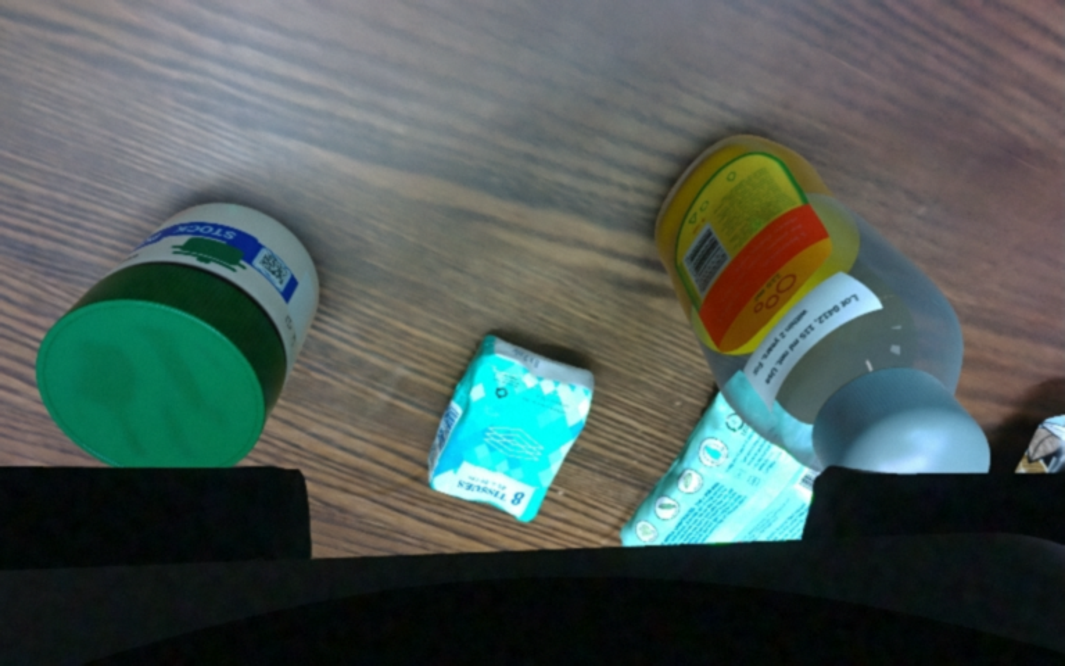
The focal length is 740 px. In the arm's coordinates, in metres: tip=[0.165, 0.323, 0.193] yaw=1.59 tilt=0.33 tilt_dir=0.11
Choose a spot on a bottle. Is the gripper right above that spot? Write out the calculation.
Bottle: pixel (803, 332)
Where the gripper would land: (521, 129)
Offset right in the image ≈ 0.064 m
Offset up in the image ≈ -0.015 m
Image right, in the arm's axes = (cos(yaw), sin(yaw)) = (cos(1.59), sin(1.59)) = (-0.019, 1.000)
Image up, in the arm's axes = (-sin(yaw), cos(yaw)) = (-1.000, -0.019)
Move = offset right × image right + offset up × image up = 0.064 × (-0.019, 1.000) + (-0.015) × (-1.000, -0.019) = (0.014, 0.064) m
Target = tip + move = (0.165, 0.323) + (0.014, 0.064) = (0.179, 0.387) m
Length of the move = √(0.014² + 0.064²) = 0.066 m
Lined up (within 0.02 m)? 0.066 ≥ 0.02, so no
